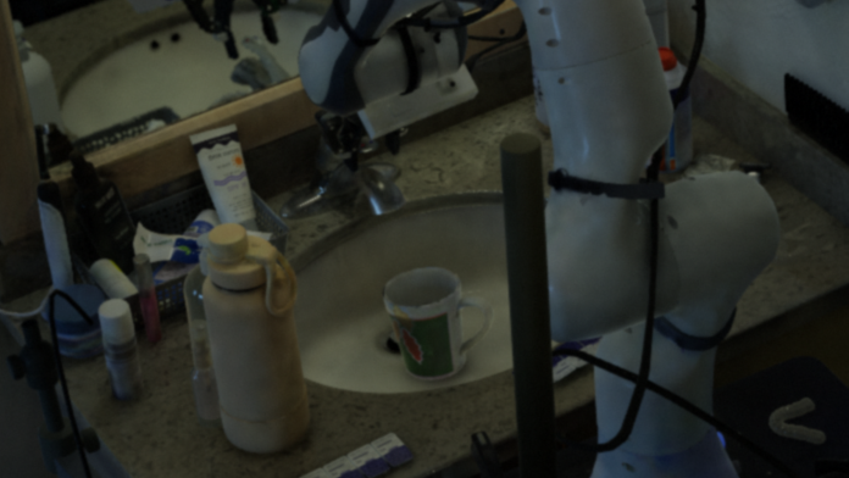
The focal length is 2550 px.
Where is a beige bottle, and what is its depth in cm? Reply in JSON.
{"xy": [256, 403], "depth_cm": 267.3}
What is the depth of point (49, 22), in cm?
285.5
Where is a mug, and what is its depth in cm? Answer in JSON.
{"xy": [412, 293], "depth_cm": 304.4}
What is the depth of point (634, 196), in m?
2.25
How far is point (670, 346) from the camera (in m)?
2.35
